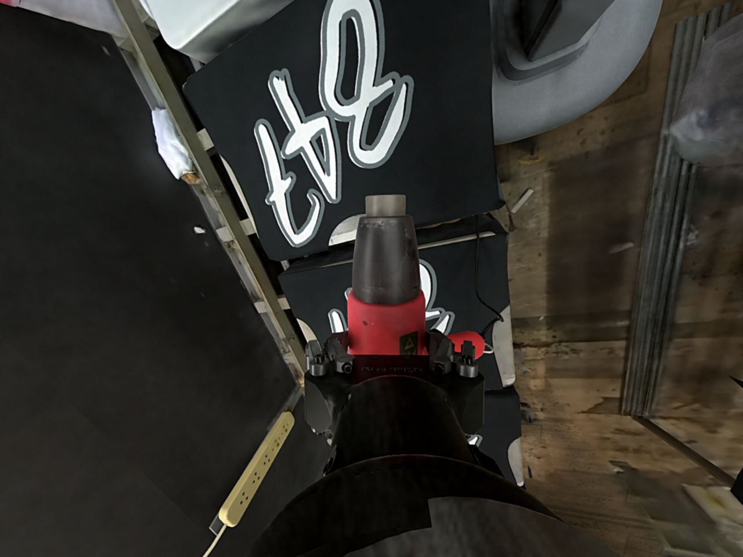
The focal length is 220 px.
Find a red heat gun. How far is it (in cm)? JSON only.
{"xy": [386, 234], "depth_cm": 15.9}
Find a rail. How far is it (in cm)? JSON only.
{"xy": [168, 95], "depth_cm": 47.7}
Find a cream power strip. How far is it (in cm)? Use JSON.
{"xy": [271, 440], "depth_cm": 61.1}
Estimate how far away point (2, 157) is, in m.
0.339
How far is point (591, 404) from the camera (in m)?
1.387
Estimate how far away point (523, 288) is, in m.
1.207
